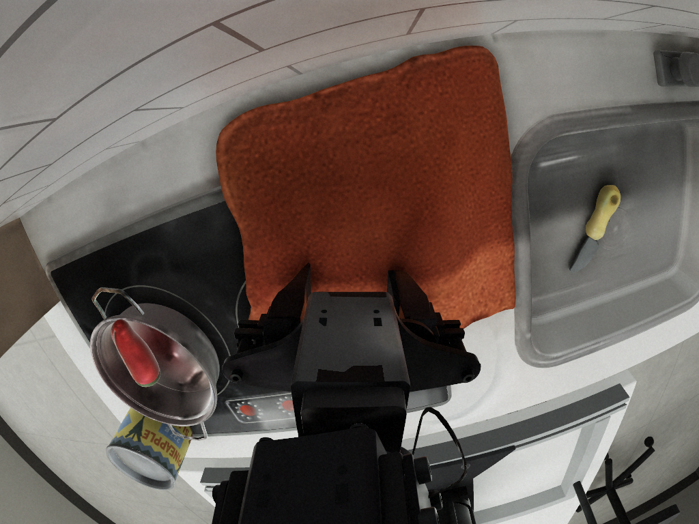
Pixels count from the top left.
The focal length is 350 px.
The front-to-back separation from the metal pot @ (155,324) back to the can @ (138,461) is 4 centimetres.
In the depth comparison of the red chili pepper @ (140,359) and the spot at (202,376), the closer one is the red chili pepper @ (140,359).
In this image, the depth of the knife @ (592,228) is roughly 22 centimetres.
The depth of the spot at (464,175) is 16 centimetres.
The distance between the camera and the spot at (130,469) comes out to 23 centimetres.
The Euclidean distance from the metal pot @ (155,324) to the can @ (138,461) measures 15 centimetres.
